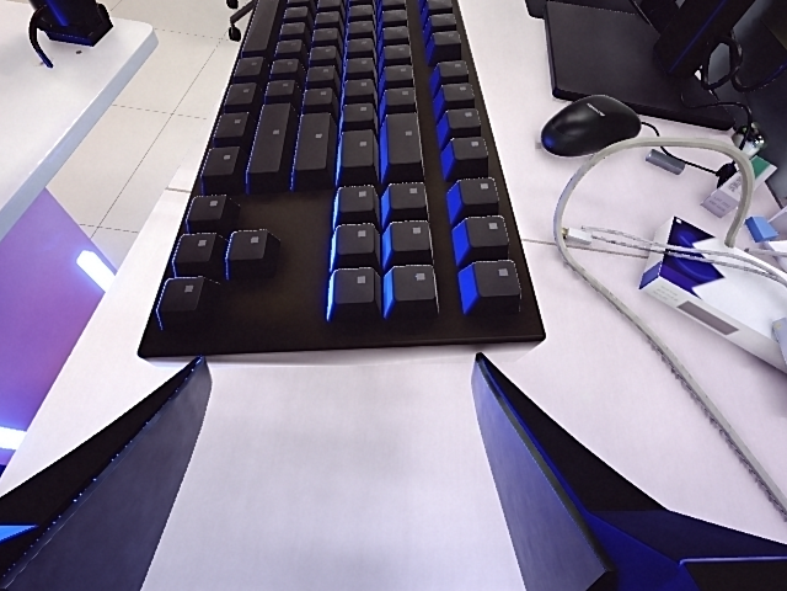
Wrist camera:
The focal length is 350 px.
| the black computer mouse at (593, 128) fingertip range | 36.3 cm |
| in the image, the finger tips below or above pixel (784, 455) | above |
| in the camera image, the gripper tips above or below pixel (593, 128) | below |
